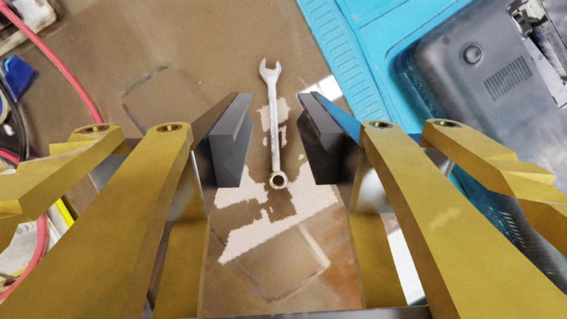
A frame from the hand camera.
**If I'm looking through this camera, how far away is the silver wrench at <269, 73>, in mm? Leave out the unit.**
157

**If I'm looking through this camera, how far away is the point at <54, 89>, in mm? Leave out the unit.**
155

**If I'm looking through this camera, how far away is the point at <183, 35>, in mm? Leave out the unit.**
155

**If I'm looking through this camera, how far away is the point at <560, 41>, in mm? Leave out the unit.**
138

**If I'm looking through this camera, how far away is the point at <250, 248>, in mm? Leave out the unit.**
175

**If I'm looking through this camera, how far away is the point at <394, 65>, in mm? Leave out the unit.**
157

